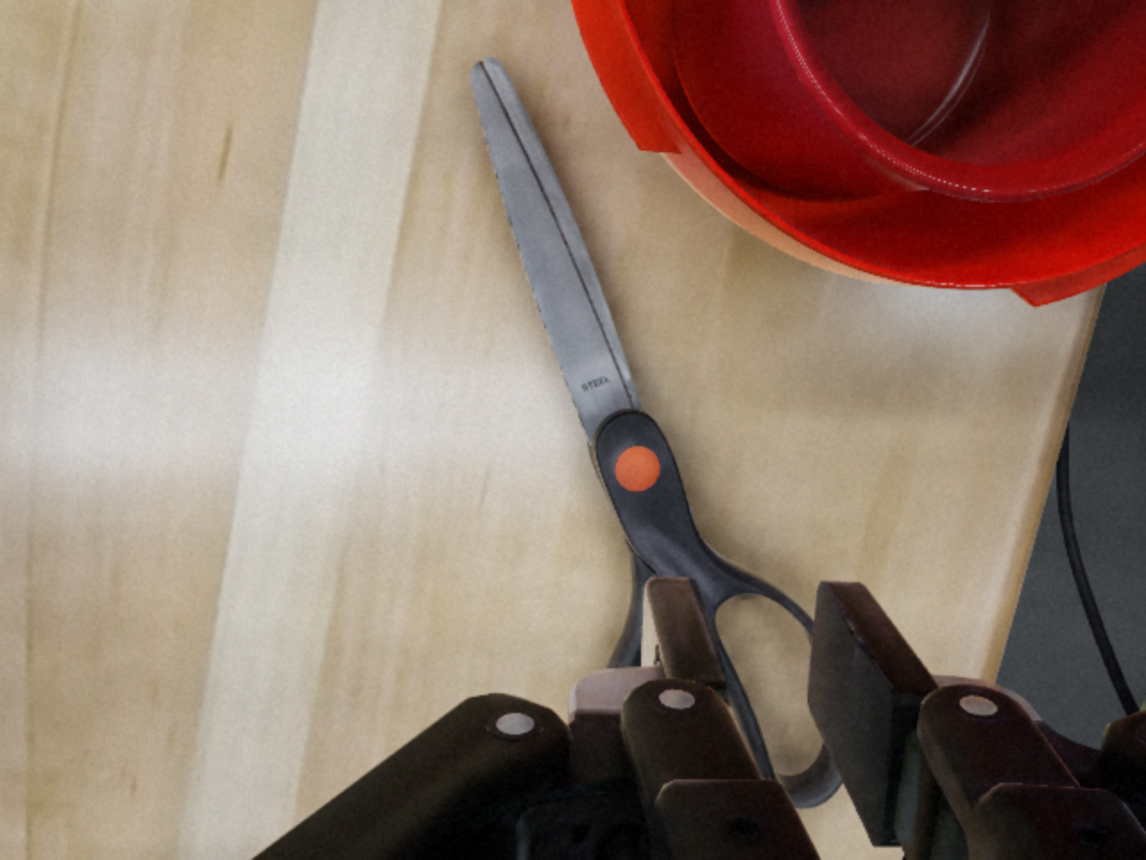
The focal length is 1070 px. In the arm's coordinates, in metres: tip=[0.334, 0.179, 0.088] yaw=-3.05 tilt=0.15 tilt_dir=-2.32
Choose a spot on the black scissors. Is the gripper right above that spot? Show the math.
Black scissors: at (579, 348)
Where the gripper would land: (638, 500)
Offset right in the picture ≈ -0.015 m
Offset up in the picture ≈ 0.036 m
Picture right, in the arm's axes = (cos(yaw), sin(yaw)) = (cos(-3.05), sin(-3.05)) = (-0.996, -0.091)
Picture up, in the arm's axes = (-sin(yaw), cos(yaw)) = (0.091, -0.996)
Move = offset right × picture right + offset up × picture up = -0.015 × (-0.996, -0.091) + 0.036 × (0.091, -0.996) = (0.018, -0.034) m
New position = tip + move = (0.334, 0.179) + (0.018, -0.034) = (0.352, 0.145) m
Distance to move = √(0.018² + (-0.034)²) = 0.038 m
Lined up (within 0.02 m)? 0.038 ≥ 0.02, so no
